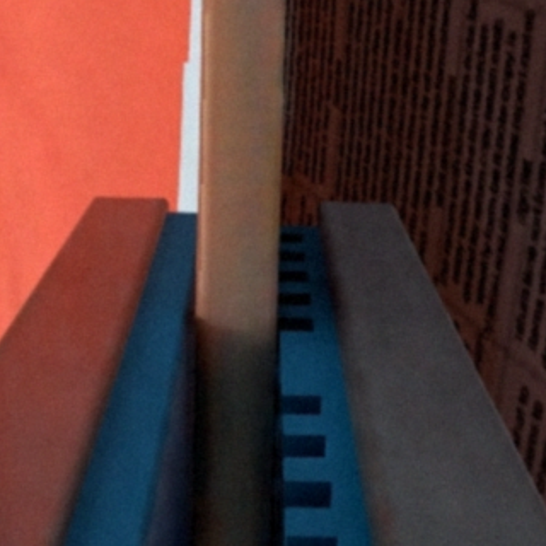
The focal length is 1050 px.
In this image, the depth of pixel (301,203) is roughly nineteen centimetres.
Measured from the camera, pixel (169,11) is twenty-four centimetres away.
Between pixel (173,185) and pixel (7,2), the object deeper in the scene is pixel (7,2).
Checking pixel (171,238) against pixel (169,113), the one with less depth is pixel (171,238).
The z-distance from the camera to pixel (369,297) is six centimetres.
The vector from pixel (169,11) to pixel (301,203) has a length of eight centimetres.
